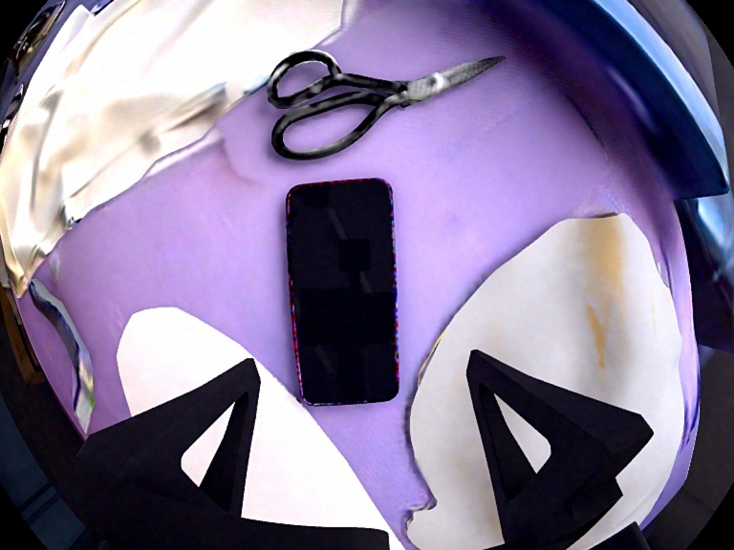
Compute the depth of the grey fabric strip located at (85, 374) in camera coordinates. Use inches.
7.4 in
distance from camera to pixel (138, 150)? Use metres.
0.181 m
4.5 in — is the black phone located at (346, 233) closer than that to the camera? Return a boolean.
false
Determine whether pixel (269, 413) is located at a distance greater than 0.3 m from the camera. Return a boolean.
false
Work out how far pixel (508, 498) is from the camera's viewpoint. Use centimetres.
7.0 cm
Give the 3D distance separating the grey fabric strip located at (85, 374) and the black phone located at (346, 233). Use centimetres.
30.9 cm
